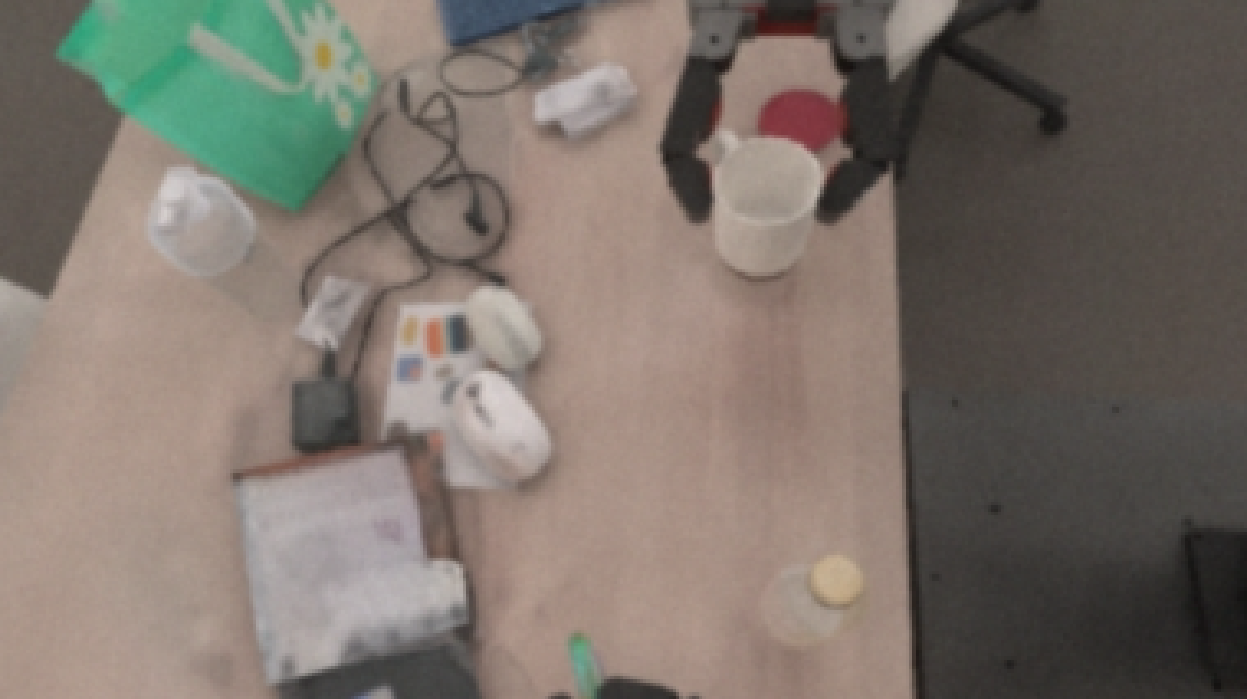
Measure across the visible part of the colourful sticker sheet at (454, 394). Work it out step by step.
Physical size ≈ 18.7 cm
Opposite edges: (448, 471), (462, 302)
Apparent size = sqrt((462 - 448)^2 + (471 - 302)^2) = 170 px
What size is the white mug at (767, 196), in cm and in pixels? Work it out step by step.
Physical size ≈ 12.6 cm
Opposite edges: (767, 137), (767, 281)
Apparent size = 281 - 137 = 144 px
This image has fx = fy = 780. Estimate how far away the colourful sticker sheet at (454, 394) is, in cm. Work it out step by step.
Distance = focal length * physical size / apparent size = 780 * 18.7 / 170 = 85.8 cm
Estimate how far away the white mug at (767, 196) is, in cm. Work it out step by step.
Distance = focal length * physical size / apparent size = 780 * 12.6 / 144 = 68.2 cm
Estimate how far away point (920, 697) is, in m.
0.953
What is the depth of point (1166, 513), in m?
0.967
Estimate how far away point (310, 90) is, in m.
0.882
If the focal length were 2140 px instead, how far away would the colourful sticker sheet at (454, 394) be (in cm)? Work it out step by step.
Distance = focal length * physical size / apparent size = 2140 * 18.7 / 170 = 235.4 cm
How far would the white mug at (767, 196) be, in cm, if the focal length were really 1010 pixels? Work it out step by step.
Distance = focal length * physical size / apparent size = 1010 * 12.6 / 144 = 88.4 cm
